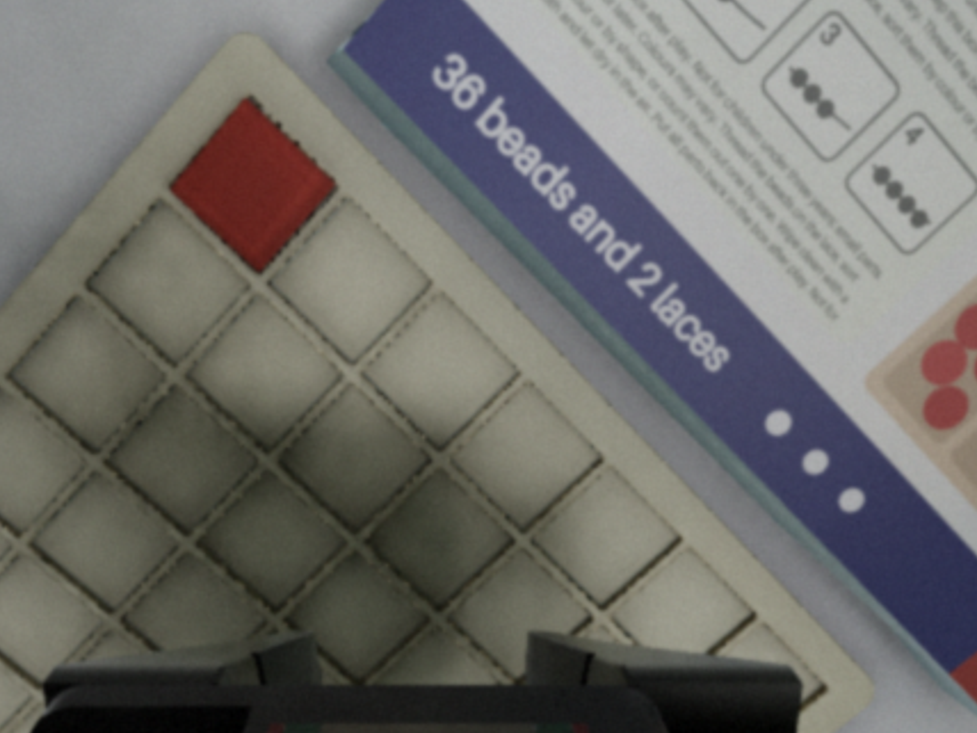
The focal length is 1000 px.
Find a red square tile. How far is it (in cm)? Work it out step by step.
Location: (236, 174)
Edge pixels: (208, 143), (300, 228)
Size in pixels = sqrt((300 - 208)**2 + (228 - 143)**2) = 125 px
True size ~ 2.5 cm
Depth = focal length * true size / size in pixels = 1000 * 2.5 / 125 = 20.0 cm
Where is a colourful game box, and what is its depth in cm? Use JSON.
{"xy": [941, 176], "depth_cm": 18.9}
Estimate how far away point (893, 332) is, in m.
0.20
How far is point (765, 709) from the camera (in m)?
0.12
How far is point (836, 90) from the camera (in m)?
0.18
